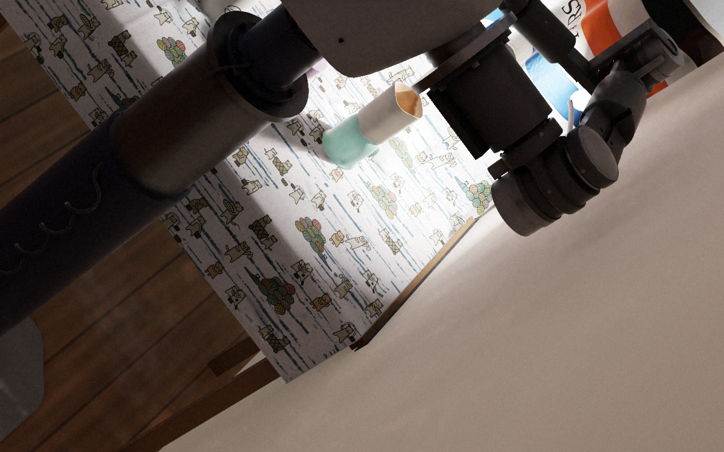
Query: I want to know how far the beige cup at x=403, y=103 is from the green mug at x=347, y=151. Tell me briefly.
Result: My estimate is 0.14 m.
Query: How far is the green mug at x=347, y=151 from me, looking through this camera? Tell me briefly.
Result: The green mug at x=347, y=151 sits about 2.70 m away.
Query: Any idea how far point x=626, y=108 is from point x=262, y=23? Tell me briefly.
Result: Just about 0.54 m.
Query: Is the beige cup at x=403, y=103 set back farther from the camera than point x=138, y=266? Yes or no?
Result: No
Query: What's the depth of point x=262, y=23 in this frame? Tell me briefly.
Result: Approximately 2.12 m.
